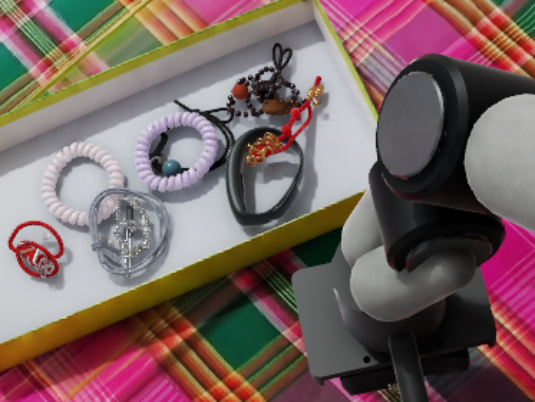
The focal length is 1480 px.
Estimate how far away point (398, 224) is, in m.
0.687
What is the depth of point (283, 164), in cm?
95.6
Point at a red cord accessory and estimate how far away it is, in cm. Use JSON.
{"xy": [20, 251], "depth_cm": 93.7}
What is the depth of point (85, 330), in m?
0.919
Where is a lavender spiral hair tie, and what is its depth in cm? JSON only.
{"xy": [205, 124], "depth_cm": 95.6}
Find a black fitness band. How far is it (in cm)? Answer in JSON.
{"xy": [234, 167], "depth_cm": 93.7}
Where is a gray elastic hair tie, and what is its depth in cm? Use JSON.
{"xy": [99, 246], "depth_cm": 92.9}
